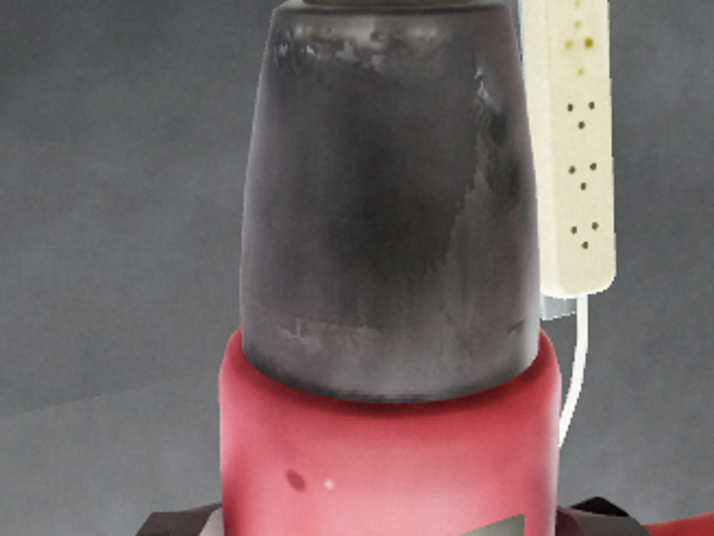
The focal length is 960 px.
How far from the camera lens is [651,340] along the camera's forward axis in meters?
0.798

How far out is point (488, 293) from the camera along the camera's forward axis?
0.170m

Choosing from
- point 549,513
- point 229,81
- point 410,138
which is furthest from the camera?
point 229,81

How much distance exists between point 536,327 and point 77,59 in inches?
17.63

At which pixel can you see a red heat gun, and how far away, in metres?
(349, 205), 0.163 metres

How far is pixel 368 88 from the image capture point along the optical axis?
16.0 centimetres

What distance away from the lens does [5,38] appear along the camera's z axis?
54.8cm

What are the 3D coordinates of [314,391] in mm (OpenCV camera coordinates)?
(-8, 22, 174)

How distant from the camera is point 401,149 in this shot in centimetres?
16.1

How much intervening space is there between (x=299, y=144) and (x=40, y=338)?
0.452 metres

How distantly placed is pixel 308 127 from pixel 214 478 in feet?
1.669

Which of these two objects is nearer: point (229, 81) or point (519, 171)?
point (519, 171)

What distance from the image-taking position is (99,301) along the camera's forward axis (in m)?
0.589

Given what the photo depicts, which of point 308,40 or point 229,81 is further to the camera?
point 229,81

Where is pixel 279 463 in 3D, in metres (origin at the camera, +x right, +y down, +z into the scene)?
(-0.014, 0.036, 0.176)

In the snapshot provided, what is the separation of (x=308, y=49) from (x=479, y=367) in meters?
0.063

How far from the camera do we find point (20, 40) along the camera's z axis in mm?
552

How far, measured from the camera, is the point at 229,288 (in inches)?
24.65

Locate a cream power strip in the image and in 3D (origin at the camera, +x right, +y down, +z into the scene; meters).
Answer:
(580, 160), at (0.148, -0.071, 0.647)
